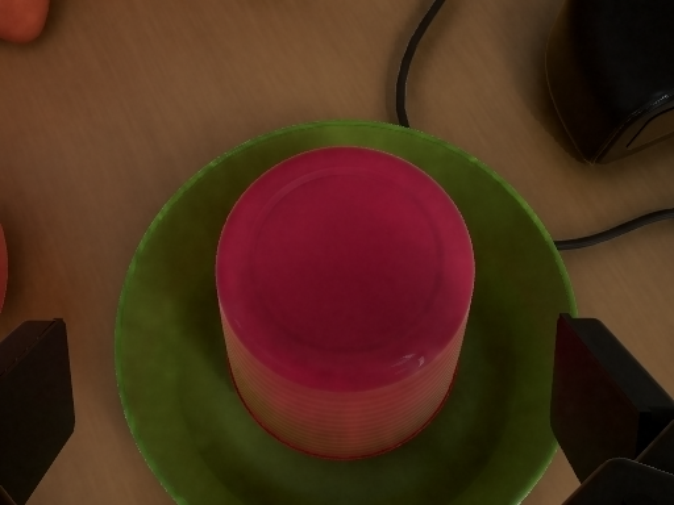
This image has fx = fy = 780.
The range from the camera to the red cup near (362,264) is 16.7cm.
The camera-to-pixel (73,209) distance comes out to 26.1cm.
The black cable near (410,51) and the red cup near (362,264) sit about 12.7cm from each other.
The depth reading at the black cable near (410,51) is 27.0cm.
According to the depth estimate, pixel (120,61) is 28.0cm from the camera.
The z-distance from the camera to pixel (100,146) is 26.8cm.
